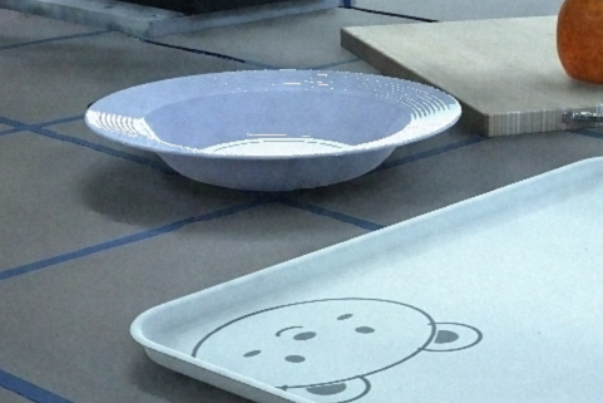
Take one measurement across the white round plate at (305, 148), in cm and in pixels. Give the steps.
Physical span ~ 19.8 cm
Edge pixels: (91, 130), (445, 130)
Apparent span = 445 - 91 = 354 px
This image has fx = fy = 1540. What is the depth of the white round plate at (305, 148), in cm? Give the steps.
Distance = focal length * physical span / apparent span = 1540 * 19.8 / 354 = 86.1 cm
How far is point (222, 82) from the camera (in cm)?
99.8
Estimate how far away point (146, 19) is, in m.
1.324
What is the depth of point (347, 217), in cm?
83.9
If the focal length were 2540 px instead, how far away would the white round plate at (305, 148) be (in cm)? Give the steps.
Distance = focal length * physical span / apparent span = 2540 * 19.8 / 354 = 142.1 cm
